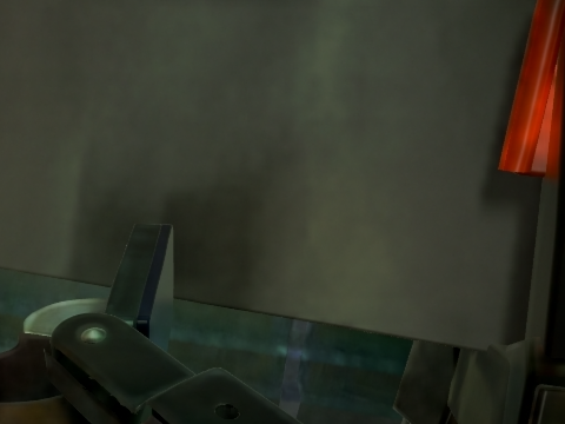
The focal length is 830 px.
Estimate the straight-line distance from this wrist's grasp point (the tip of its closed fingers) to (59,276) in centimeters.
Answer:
6.8

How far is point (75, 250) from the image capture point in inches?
7.01

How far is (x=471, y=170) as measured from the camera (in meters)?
0.173

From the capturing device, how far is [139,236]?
0.149 metres

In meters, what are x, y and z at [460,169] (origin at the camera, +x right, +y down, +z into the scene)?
(0.037, -0.009, 0.173)

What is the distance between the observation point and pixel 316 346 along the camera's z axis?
1.013 meters

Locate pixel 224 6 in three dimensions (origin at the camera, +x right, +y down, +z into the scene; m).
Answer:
(-0.012, -0.044, 0.177)

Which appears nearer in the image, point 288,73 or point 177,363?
point 177,363

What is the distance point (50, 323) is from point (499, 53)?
0.105m

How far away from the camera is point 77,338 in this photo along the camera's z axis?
0.369 feet

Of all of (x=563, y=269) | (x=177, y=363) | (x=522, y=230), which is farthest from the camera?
(x=522, y=230)

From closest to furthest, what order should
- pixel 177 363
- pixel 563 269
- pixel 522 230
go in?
pixel 177 363, pixel 563 269, pixel 522 230

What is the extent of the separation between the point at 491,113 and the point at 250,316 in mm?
863

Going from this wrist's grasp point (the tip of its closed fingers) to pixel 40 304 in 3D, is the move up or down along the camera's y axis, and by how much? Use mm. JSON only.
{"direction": "down", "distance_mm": 108}

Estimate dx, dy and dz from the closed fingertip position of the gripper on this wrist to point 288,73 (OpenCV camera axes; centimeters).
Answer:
(-1.8, -3.8, 0.0)

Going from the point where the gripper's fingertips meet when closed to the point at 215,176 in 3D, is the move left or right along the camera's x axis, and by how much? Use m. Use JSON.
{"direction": "left", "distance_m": 0.034}

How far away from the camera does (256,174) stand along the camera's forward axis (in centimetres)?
17.6

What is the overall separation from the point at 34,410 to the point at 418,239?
9.0cm

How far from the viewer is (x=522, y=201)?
0.564 feet

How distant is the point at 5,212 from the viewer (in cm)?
17.9

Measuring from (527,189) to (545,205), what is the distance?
27 mm

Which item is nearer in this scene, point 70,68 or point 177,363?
point 177,363

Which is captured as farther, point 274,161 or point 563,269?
point 274,161

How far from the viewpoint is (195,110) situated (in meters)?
0.177

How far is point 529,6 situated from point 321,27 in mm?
42

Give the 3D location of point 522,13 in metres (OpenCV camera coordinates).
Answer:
(0.049, -0.041, 0.173)
